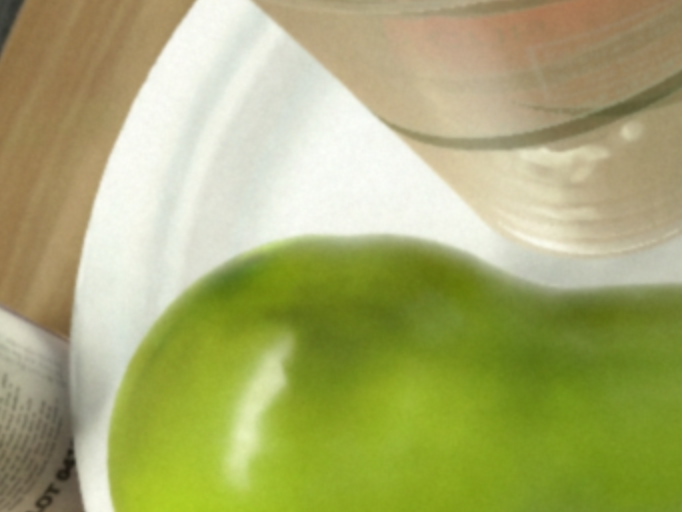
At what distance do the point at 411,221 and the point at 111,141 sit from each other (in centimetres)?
8.3

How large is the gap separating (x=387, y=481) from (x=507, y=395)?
0.68 inches

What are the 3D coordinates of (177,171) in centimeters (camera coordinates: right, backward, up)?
(-3.4, -18.1, 1.8)

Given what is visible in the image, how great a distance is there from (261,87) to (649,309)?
0.10 meters

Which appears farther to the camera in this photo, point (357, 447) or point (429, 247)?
point (429, 247)

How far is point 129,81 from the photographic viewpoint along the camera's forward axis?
8.71 inches

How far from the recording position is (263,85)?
19.0 centimetres

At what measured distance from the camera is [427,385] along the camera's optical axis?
9.8 cm

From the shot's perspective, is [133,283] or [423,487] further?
[133,283]

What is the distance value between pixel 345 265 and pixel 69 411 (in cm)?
8.0

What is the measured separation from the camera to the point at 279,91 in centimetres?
19.2

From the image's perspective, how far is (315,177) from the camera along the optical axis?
0.19 meters

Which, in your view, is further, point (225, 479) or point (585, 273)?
point (585, 273)

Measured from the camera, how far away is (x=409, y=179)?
0.18 m

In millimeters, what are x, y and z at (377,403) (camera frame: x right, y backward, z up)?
(4, -97, -16)

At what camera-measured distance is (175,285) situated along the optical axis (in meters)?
0.17

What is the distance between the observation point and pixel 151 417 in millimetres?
103

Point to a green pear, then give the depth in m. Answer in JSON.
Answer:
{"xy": [407, 389], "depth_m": 0.098}
